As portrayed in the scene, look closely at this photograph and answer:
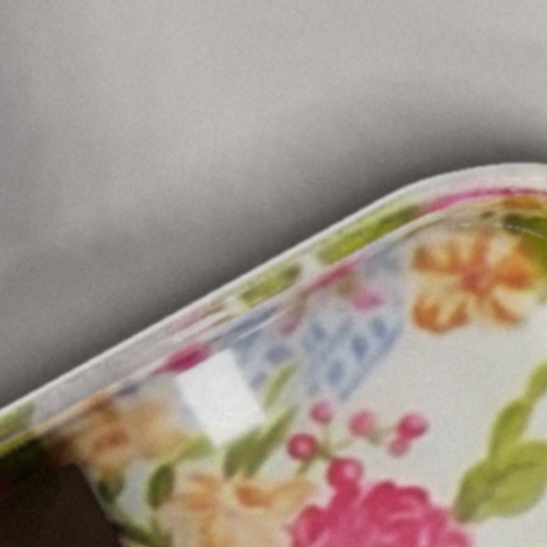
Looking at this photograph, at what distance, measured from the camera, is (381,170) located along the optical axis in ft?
0.547

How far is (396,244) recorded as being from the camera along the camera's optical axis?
16.4 centimetres

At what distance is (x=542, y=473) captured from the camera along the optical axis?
17.9cm

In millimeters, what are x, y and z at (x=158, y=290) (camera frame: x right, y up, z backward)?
(-13, -2, -170)

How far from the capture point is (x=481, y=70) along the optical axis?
0.163 meters

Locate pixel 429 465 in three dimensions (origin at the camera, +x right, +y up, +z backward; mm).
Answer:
(19, -24, -177)

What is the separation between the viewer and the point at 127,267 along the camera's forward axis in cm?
16.8

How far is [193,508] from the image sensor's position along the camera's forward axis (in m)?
0.176

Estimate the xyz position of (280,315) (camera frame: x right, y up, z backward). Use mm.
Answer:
(1, -5, -167)

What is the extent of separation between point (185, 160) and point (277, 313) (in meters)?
0.020

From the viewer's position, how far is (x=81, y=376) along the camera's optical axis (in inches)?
6.03

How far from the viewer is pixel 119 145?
162 millimetres

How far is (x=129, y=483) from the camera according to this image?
17.4 centimetres
